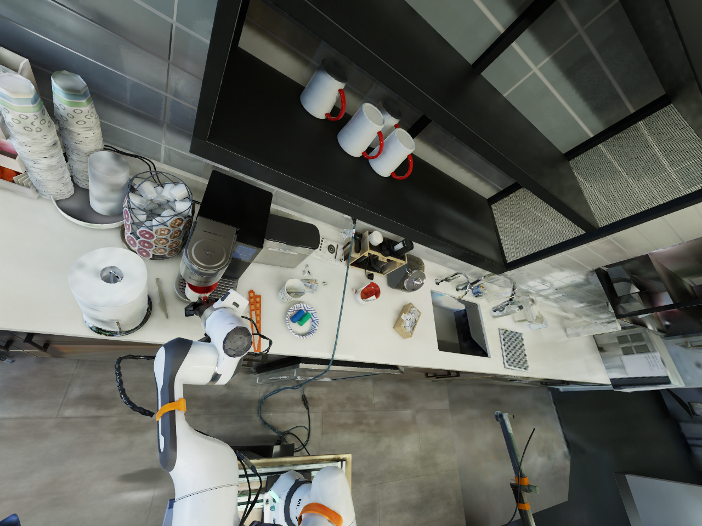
straight-line distance the mug at (324, 80) to the paper towel roll at (119, 297) - 70.1 centimeters
viewer distance to the paper towel roll at (119, 297) - 63.7 centimeters
depth reading for the mug at (324, 80) - 68.2 centimeters
camera depth of the spot at (266, 43) - 68.9 centimeters
